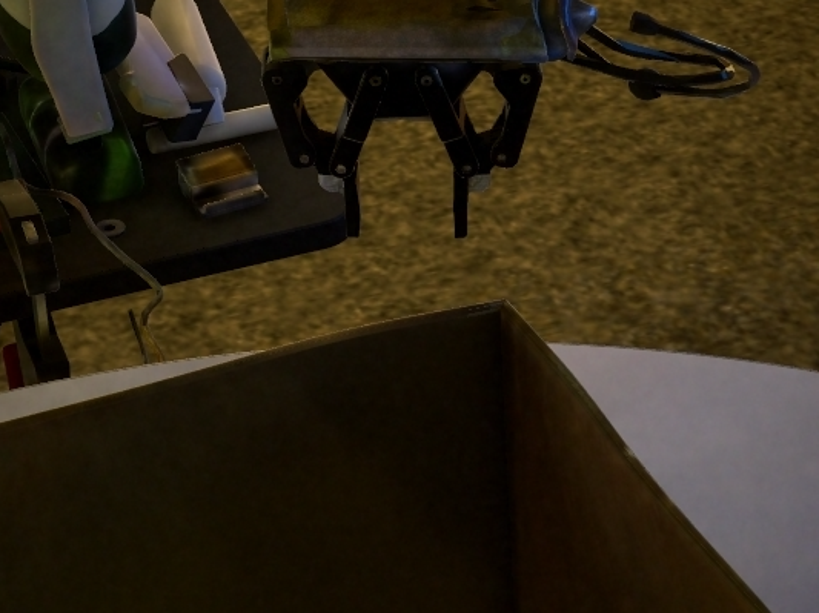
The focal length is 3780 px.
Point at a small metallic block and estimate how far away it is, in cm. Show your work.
Position in the image: (231, 166)
Endpoints: (182, 191), (256, 171)
Span in the image = √((256 − 182)² + (191 − 171)²) = 77 px
True span ≈ 4.6 cm
Depth = focal length × true span ÷ span in the image = 3780 × 4.6 ÷ 77 = 225.8 cm
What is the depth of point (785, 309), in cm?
344.8
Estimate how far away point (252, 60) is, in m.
2.406
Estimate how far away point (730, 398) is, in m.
2.097
